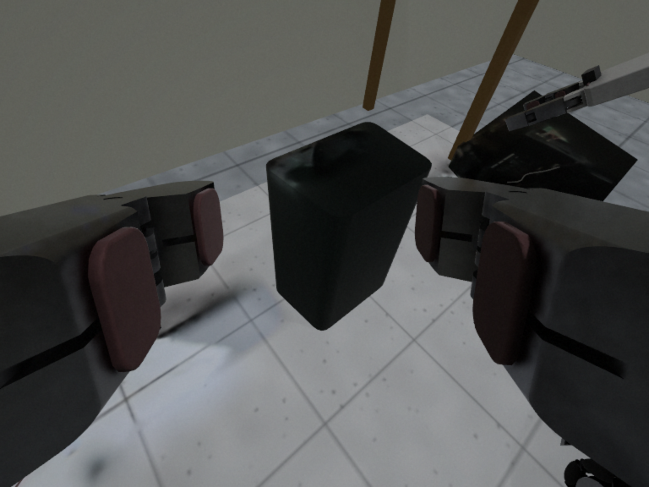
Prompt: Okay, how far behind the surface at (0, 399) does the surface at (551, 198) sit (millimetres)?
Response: 36 mm

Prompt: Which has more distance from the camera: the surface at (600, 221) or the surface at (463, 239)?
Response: the surface at (463, 239)

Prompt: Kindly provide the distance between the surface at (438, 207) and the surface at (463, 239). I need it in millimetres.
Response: 15 mm

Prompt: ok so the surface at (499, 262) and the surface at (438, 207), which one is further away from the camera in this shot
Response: the surface at (438, 207)

